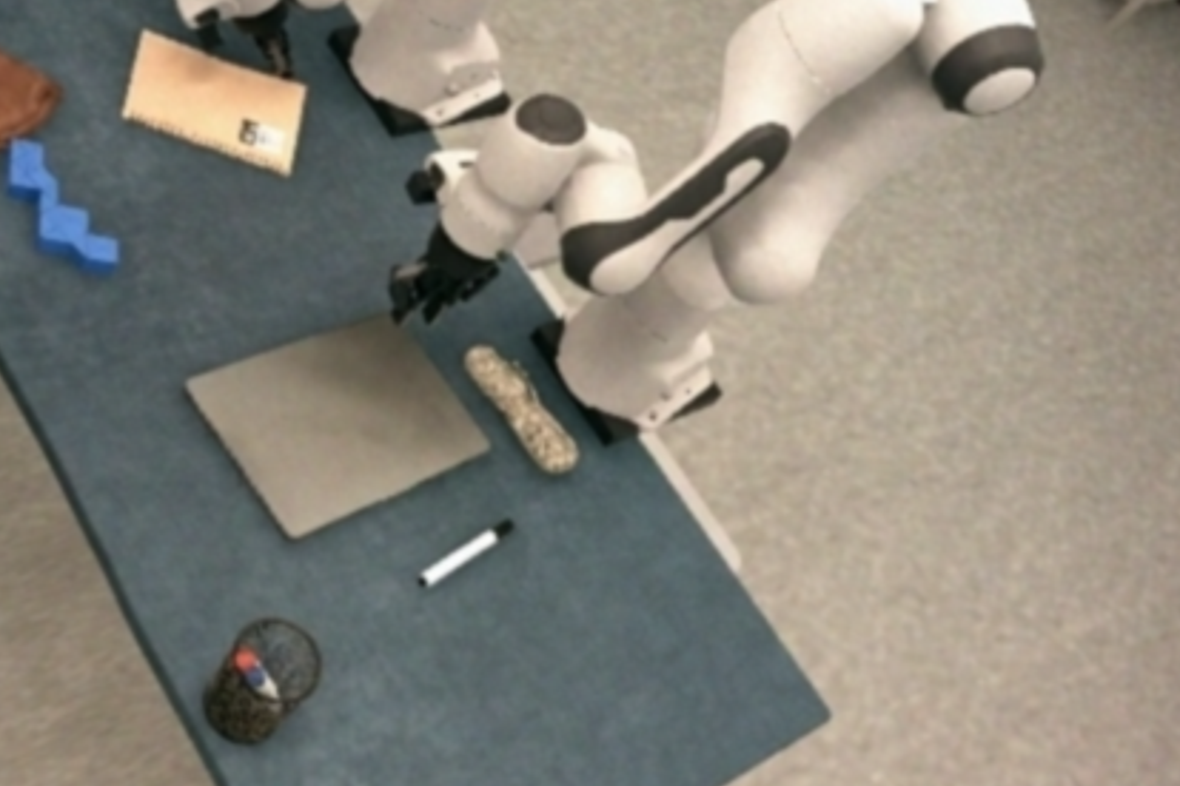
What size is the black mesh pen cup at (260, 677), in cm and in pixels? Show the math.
True size ≈ 13.0 cm
Opposite edges: (211, 727), (306, 632)
Size in pixels = √((306 − 211)² + (727 − 632)²) = 134 px
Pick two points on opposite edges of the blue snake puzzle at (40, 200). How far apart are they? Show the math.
True size ≈ 17.1 cm
Opposite edges: (6, 157), (97, 273)
Size in pixels = √((97 − 6)² + (273 − 157)²) = 147 px
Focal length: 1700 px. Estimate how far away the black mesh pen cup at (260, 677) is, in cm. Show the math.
Distance = focal length × true size / size in pixels = 1700 × 13.0 / 134 = 164.9 cm
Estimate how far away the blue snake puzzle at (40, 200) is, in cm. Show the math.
Distance = focal length × true size / size in pixels = 1700 × 17.1 / 147 = 197.8 cm
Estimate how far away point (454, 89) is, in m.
2.225
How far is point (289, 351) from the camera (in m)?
1.918
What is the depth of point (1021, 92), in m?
1.583
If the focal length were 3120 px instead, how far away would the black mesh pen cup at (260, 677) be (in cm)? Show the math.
Distance = focal length × true size / size in pixels = 3120 × 13.0 / 134 = 302.7 cm
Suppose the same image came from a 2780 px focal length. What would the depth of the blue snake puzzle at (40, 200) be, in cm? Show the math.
Distance = focal length × true size / size in pixels = 2780 × 17.1 / 147 = 323.4 cm
